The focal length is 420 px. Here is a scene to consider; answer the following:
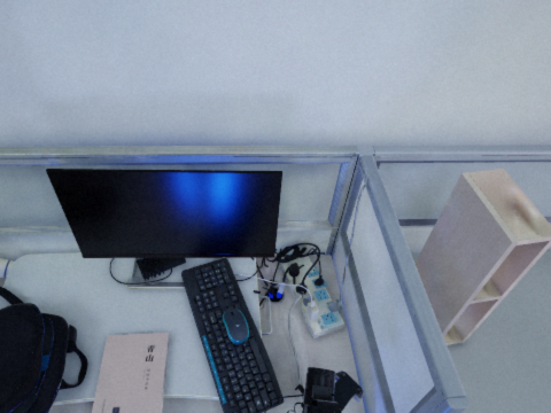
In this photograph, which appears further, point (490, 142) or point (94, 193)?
point (490, 142)

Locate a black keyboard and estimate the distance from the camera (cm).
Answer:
[239,382], 104.2 cm

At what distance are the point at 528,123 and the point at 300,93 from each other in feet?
2.085

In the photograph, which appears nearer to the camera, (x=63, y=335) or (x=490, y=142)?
(x=63, y=335)

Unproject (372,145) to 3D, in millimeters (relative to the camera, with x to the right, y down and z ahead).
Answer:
(265, -168, 1150)

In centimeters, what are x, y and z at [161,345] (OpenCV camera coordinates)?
(-29.8, 36.4, 108.8)

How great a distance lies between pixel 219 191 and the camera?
1.024 meters

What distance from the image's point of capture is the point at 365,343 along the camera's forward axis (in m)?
1.095

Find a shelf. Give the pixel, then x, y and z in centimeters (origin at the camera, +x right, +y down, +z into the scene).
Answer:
(457, 254), at (44.6, 11.7, 103.8)

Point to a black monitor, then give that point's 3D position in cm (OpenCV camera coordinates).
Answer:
[149, 227], at (-33.4, 5.6, 110.5)

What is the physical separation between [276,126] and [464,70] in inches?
18.41

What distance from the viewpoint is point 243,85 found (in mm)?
982

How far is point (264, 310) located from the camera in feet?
4.162

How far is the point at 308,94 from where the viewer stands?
101.5cm

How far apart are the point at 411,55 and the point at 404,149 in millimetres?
251

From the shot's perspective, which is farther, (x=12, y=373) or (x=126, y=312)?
(x=126, y=312)

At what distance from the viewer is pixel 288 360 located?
116.8 centimetres

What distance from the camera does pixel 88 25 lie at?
0.850 metres

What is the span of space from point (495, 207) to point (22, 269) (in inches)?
50.65

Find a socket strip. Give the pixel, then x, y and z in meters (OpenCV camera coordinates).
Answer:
[315,314], at (0.114, 0.312, 1.208)

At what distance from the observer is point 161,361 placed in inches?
41.75
